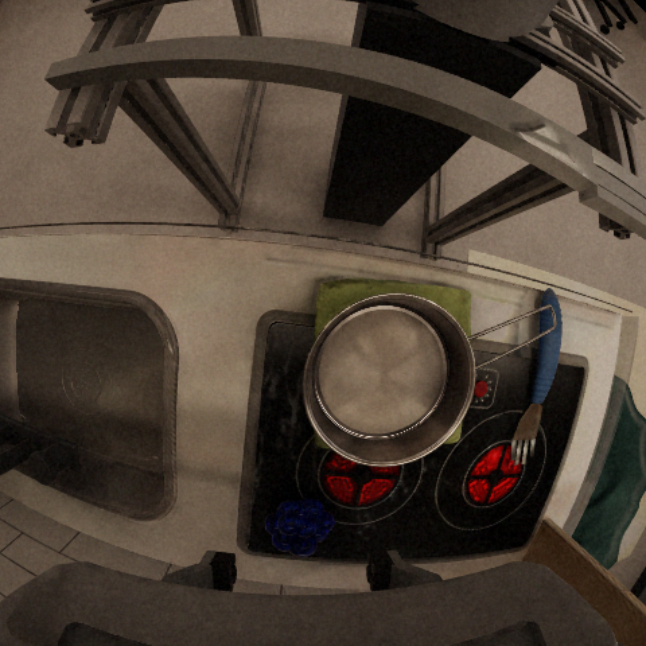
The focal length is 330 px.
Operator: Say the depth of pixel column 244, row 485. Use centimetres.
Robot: 20.6 centimetres.
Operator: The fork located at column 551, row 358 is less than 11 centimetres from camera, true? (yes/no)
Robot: No.
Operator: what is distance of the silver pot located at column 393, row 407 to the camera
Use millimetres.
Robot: 203 millimetres.
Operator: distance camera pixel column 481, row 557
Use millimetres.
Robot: 223 millimetres.
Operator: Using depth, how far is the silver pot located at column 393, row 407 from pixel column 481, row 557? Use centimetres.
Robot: 19.3 centimetres.
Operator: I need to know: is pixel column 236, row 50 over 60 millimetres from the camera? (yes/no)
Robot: Yes.
